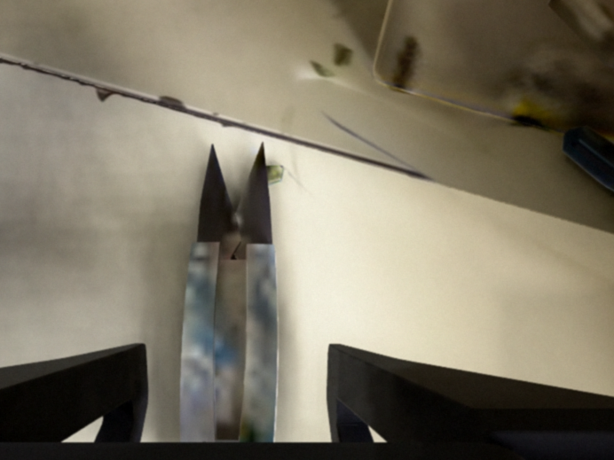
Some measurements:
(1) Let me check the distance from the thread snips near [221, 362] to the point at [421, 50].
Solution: About 0.122 m
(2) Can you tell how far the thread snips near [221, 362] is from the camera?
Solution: About 0.136 m
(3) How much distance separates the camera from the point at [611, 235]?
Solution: About 0.176 m
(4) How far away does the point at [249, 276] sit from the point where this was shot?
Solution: About 0.147 m
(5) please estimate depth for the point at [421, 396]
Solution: About 0.063 m
